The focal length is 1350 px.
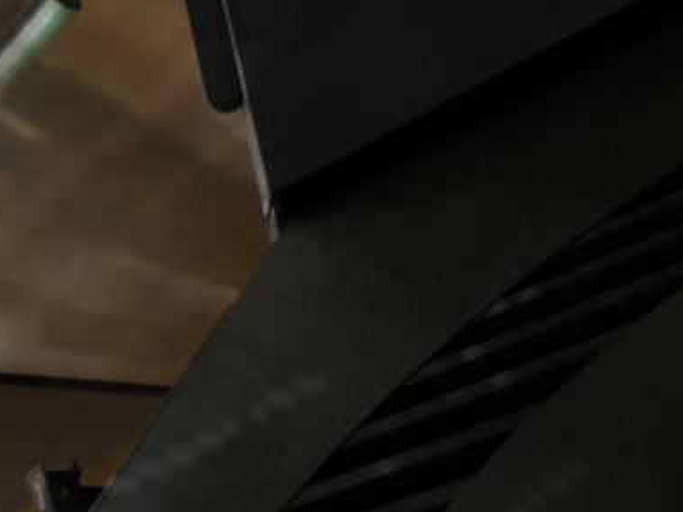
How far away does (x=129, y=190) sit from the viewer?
3.955 feet

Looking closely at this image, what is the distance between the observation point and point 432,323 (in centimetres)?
11.0

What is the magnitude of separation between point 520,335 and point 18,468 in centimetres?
171.4

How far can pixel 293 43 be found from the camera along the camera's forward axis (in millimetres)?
166

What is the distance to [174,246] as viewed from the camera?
1336 millimetres

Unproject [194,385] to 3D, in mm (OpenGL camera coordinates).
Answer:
(-15, -13, -134)

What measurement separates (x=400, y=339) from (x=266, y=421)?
0.014m

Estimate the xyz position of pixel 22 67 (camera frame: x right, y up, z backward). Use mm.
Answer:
(-216, 128, -904)

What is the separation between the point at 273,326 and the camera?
0.134m

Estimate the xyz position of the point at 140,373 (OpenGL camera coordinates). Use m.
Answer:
(-0.241, -0.141, -1.613)

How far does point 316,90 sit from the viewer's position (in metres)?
0.163

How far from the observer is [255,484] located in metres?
0.105

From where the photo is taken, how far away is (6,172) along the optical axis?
1109 mm

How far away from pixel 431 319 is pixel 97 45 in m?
0.917

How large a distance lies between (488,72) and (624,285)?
0.189 feet

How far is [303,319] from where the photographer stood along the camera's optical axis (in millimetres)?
130
